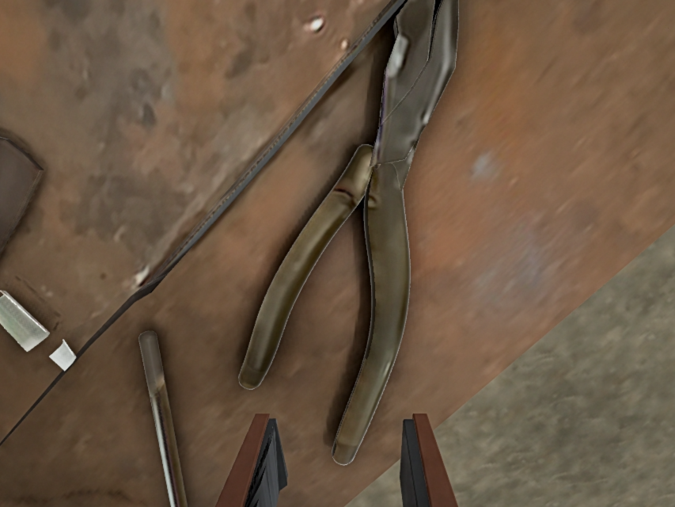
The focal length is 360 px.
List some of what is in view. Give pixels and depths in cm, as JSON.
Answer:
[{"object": "thin silver bent rod", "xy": [176, 474], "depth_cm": 19.1}, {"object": "olive brown handled pliers", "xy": [388, 253], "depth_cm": 14.9}]

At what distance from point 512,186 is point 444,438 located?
0.708 meters

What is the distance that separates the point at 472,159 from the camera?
15.7 centimetres

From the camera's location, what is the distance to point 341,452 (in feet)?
0.576

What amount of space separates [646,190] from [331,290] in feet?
0.497

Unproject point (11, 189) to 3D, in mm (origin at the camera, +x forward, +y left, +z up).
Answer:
(166, 142, 28)

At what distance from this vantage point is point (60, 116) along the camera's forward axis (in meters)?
0.162

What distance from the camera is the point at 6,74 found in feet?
0.521

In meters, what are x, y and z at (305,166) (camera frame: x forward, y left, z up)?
(0.161, 0.014, 0.039)

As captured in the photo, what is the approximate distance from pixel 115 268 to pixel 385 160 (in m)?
0.135

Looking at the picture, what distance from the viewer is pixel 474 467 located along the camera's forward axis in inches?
28.89

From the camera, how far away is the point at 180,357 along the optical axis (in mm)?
184

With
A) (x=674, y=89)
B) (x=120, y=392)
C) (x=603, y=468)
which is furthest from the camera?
(x=603, y=468)

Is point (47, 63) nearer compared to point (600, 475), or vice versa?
point (47, 63)

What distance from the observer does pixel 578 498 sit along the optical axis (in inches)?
29.15

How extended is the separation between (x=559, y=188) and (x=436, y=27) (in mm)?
88

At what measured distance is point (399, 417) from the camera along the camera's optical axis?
0.186m

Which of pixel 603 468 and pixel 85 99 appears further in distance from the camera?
pixel 603 468
